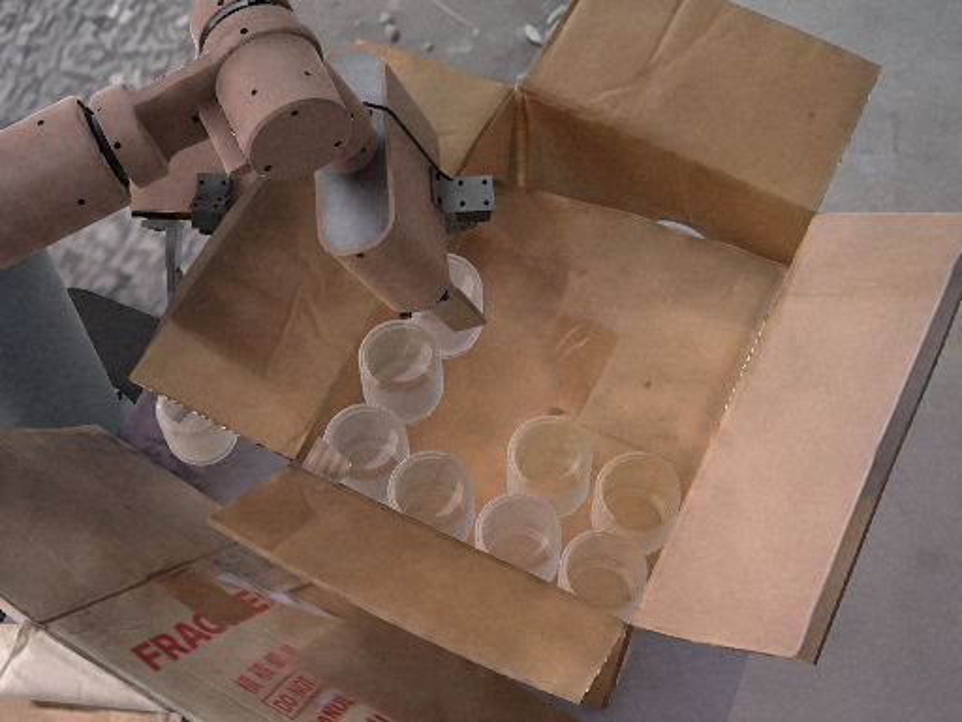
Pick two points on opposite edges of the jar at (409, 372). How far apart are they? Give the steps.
Physical size ≈ 6.0 cm
Edges: (360, 372), (442, 372)
Apparent size = 442 − 360 = 82 px
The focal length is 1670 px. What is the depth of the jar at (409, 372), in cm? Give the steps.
Depth = focal length × physical size / apparent size = 1670 × 6.0 / 82 = 122.2 cm
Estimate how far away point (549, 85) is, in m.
1.292
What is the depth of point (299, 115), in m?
0.866
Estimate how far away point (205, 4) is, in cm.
90.8
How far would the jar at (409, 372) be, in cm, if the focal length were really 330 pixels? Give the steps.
Depth = focal length × physical size / apparent size = 330 × 6.0 / 82 = 24.1 cm
